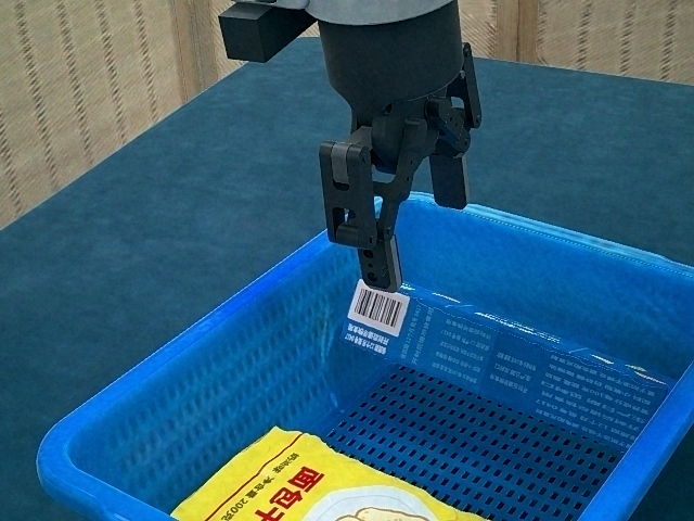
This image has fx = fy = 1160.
1. Depth estimate for the blue box @ (631, 394), please.
(A) 66.1 centimeters (B) 138.5 centimeters
(A) 66.1 centimeters
2. Which sits further from the lens, point (656, 67) or point (196, 149)?
(A) point (196, 149) (B) point (656, 67)
(B) point (656, 67)
3. distance from camera to point (688, 142)?
(A) 108.9 centimeters (B) 76.5 centimeters
(A) 108.9 centimeters
4. Let me know the depth of point (644, 27).
(A) 139.7 centimeters (B) 281.0 centimeters (C) 69.4 centimeters (D) 565.2 centimeters
(A) 139.7 centimeters
5. Which one is less deep in the scene, point (323, 390) or point (362, 80)?
(A) point (323, 390) (B) point (362, 80)
(B) point (362, 80)
